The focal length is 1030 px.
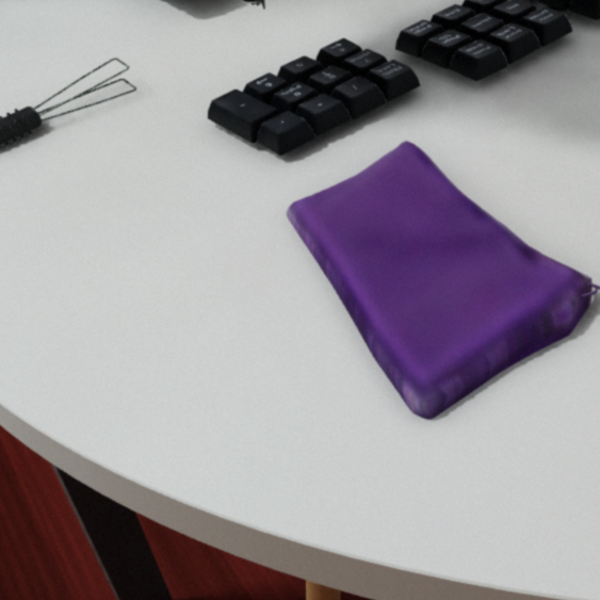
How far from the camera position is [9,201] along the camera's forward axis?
0.43 metres

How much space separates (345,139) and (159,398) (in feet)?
0.51

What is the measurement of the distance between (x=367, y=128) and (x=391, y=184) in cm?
6.5

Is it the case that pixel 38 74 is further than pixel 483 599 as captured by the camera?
Yes

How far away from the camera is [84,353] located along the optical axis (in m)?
0.34

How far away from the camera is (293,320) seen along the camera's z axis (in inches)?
13.24

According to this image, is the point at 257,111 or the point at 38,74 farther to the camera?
the point at 38,74

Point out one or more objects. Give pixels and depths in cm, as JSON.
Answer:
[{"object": "wire keycap puller", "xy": [26, 115], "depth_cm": 47.5}]

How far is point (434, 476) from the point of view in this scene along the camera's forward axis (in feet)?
0.90

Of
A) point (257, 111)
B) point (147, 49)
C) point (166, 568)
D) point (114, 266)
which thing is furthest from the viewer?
point (166, 568)

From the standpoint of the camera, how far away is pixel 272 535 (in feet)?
0.88

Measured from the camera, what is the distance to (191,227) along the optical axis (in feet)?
1.29

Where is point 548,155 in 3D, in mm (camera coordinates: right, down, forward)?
(92, -53, 387)

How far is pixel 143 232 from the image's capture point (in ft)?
1.30

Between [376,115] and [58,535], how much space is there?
0.99 m

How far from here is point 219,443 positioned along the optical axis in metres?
0.30

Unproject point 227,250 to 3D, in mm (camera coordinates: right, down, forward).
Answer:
(-26, -18, 375)

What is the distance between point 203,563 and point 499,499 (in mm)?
996
